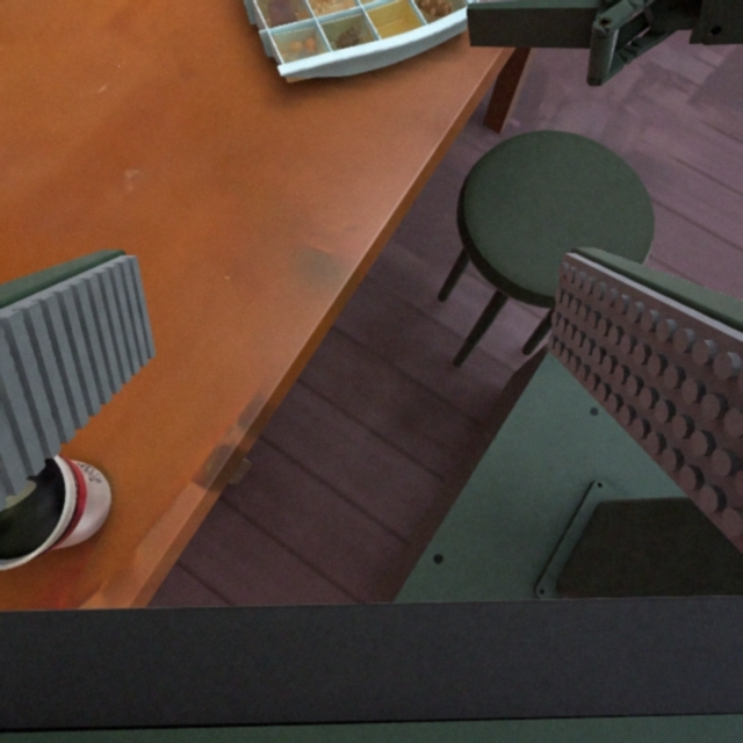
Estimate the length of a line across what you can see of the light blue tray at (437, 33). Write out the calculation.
Real size: about 13.1 cm
Opposite edges: (261, 39), (446, 39)
Size in pixels = 446 - 261 = 185 px
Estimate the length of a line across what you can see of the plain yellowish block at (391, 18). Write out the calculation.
Real size: about 3.1 cm
Opposite edges: (373, 25), (414, 11)
Size in pixels = sqrt((414 - 373)^2 + (25 - 11)^2) = 43 px
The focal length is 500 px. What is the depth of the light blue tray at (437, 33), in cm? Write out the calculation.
Depth = focal length * real size / size in pixels = 500 * 13.1 / 185 = 35.4 cm
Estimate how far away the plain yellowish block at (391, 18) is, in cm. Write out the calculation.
Depth = focal length * real size / size in pixels = 500 * 3.1 / 43 = 36.0 cm
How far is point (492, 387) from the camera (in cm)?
105.2
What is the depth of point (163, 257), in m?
0.31
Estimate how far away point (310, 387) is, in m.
1.04
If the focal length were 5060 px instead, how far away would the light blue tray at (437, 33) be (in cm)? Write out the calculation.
Depth = focal length * real size / size in pixels = 5060 * 13.1 / 185 = 358.3 cm
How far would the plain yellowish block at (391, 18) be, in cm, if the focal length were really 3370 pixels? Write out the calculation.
Depth = focal length * real size / size in pixels = 3370 * 3.1 / 43 = 243.0 cm
